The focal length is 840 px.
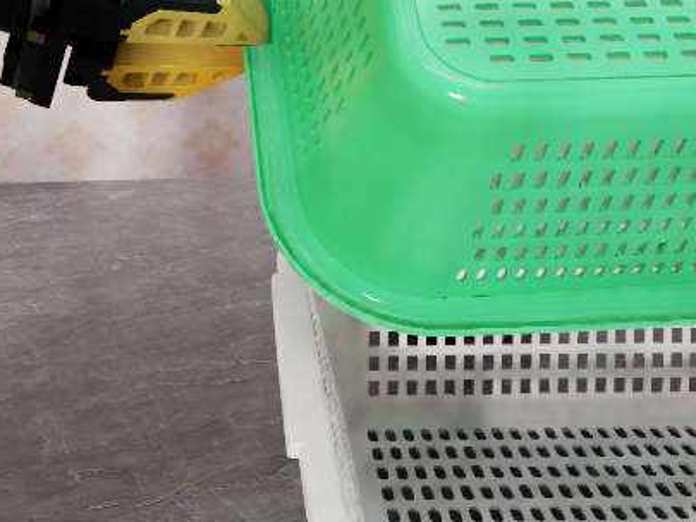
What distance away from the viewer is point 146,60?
333 millimetres

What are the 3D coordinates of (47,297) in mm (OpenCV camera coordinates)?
(-221, 27, 600)

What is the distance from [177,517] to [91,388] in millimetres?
128

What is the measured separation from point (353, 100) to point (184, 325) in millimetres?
332

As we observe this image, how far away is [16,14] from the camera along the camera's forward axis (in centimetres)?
30.1

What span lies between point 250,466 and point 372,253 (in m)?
0.183

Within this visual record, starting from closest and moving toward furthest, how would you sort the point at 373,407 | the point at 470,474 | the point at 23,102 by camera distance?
the point at 470,474 → the point at 373,407 → the point at 23,102

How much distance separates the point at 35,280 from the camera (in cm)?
62.6

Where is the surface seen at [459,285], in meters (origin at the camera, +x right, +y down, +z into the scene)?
(0.039, 0.009, 0.310)

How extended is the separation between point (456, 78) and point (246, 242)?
0.489m

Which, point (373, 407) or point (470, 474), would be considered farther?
point (373, 407)

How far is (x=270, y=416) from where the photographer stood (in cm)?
47.8

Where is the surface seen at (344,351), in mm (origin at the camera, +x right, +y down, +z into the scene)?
(-3, 49, 465)

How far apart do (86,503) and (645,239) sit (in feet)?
0.908

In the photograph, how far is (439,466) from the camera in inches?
17.26

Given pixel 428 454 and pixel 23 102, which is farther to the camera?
pixel 23 102

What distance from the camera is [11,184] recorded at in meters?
0.837

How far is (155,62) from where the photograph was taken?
334 millimetres

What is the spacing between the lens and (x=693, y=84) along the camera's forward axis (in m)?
0.255

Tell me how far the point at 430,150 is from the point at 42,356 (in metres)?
0.358

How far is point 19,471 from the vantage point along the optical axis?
419 mm

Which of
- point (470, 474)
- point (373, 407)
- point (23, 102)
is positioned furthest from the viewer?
point (23, 102)
